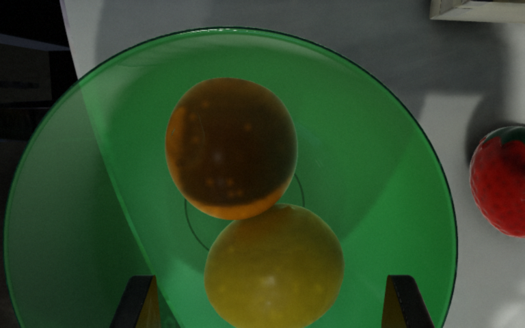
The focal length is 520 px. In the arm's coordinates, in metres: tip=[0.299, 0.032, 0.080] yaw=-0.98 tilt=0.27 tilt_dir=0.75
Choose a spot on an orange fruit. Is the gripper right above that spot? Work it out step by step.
Orange fruit: pixel (220, 117)
Spot straight below the gripper: (275, 234)
Error right in the image ≈ -0.020 m
Error up in the image ≈ 0.047 m
Image right, in the arm's axes = (cos(yaw), sin(yaw)) = (cos(-0.98), sin(-0.98)) = (0.557, -0.830)
Image up, in the arm's axes = (-sin(yaw), cos(yaw)) = (0.830, 0.557)
Move = error right · image right + error up · image up = -0.020 · (0.557, -0.830) + 0.047 · (0.830, 0.557) = (0.028, 0.043) m
New position = tip + move = (0.299, 0.032) + (0.028, 0.043) = (0.327, 0.075) m
Length of the move = √(0.028² + 0.043²) = 0.051 m
Lined up (within 0.02 m)? 0.051 ≥ 0.02, so no
